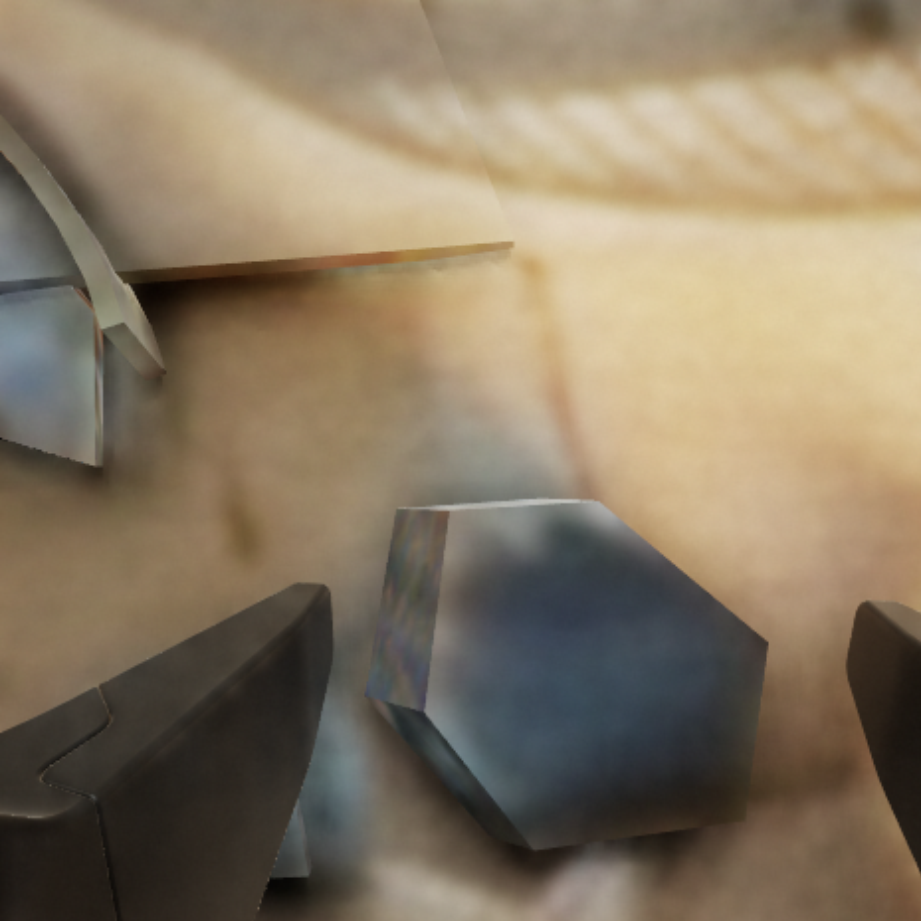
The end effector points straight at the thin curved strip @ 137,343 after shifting 6.0 centimetres left and 3.1 centimetres up.
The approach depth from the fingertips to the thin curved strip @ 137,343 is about 2.1 centimetres.
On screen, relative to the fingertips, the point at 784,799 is lower.
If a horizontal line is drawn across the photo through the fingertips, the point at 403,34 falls above it.
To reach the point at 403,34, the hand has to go left.
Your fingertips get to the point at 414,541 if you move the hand 2.2 centimetres left, 0.8 centimetres up and 1.0 centimetres forward.
